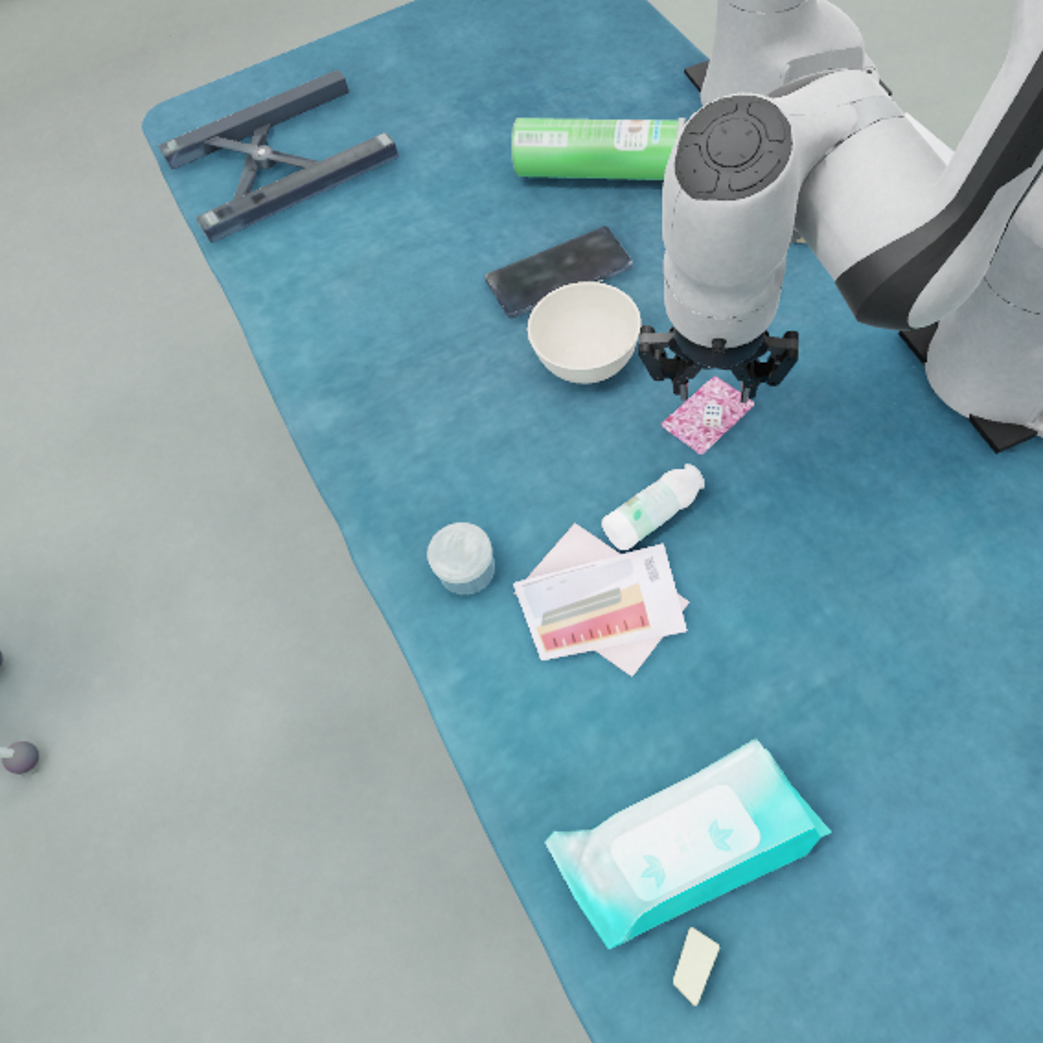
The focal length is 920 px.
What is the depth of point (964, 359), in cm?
88.3
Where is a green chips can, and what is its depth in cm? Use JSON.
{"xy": [569, 144], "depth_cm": 107.2}
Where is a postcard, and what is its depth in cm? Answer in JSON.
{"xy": [565, 611], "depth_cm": 84.8}
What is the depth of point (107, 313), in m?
2.08
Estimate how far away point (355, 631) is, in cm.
165.6
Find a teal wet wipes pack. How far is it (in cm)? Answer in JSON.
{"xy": [666, 856], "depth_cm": 70.0}
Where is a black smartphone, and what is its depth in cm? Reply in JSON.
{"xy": [606, 252], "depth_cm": 105.3}
